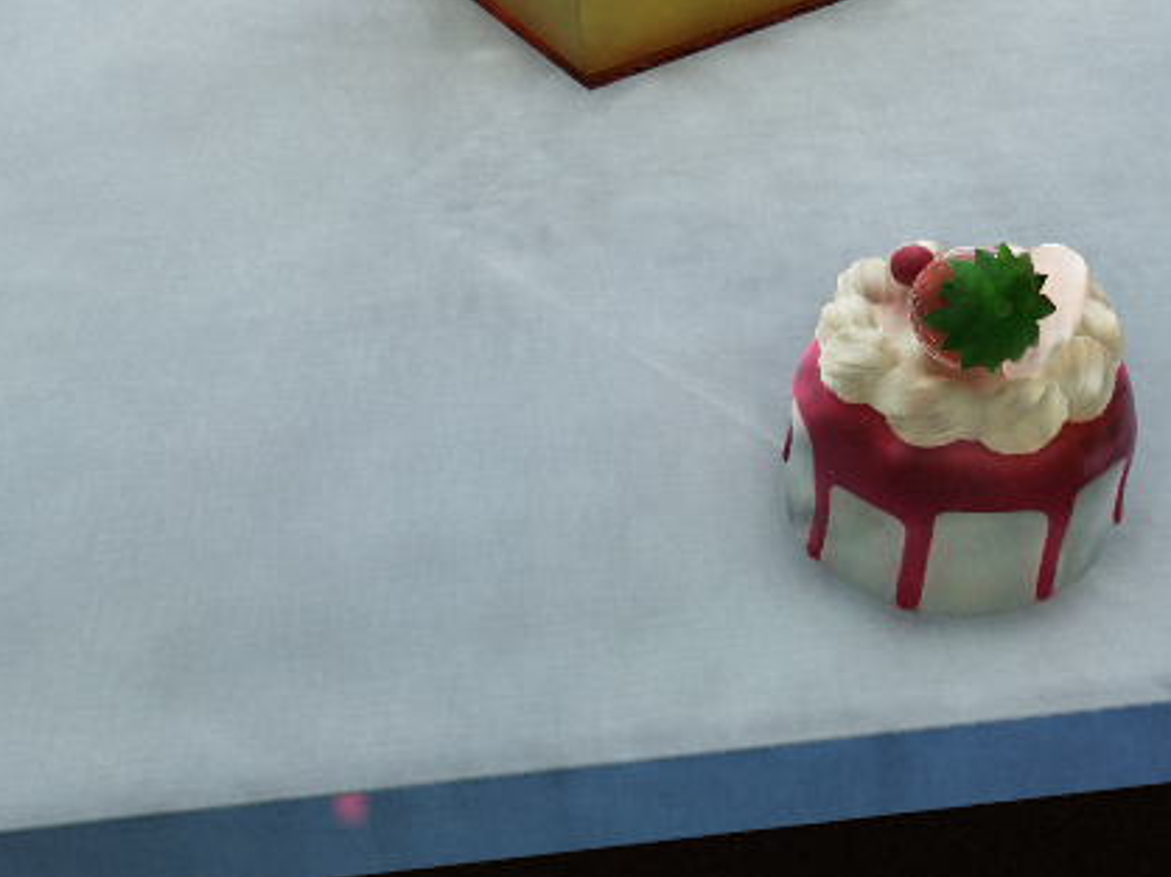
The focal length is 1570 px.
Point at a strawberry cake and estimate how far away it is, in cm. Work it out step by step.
Position in the image: (981, 357)
Edges: (790, 426), (1137, 434)
Apparent span = √((1137 - 790)² + (434 - 426)²) = 347 px
Physical span ≈ 6.5 cm
Distance = focal length × physical span / apparent span = 1570 × 6.5 / 347 = 29.4 cm
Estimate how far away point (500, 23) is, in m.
0.50
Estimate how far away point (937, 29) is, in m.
0.49
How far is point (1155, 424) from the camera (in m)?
0.34
